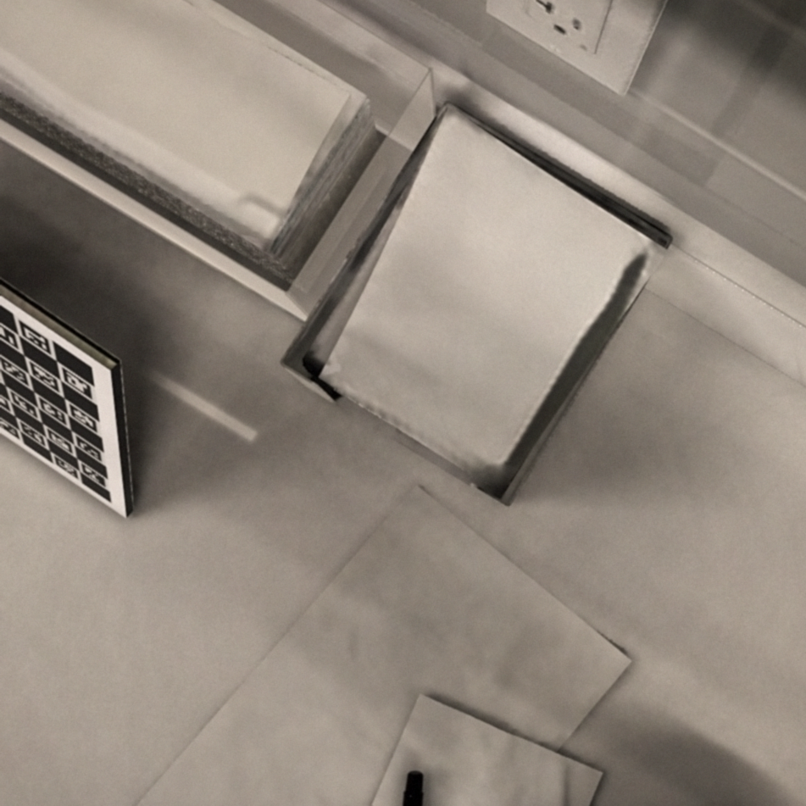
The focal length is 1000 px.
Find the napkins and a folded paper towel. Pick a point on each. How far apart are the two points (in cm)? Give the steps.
Napkins: at (447, 352), depth ≈ 53.4 cm
Folded paper towel: at (182, 115), depth ≈ 49.1 cm
Difference across the image ≈ 17.0 cm
Depth difference = 53.4 - 49.1 = 4.3 cm
Distance = sqrt(difference across the image^2 + depth difference^2) = sqrt(17.0^2 + 4.3^2) = 17.5 cm
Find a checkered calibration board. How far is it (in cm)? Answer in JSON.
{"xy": [86, 416], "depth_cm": 49.0}
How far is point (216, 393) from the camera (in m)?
0.612
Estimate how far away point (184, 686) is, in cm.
59.9
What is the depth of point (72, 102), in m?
0.488
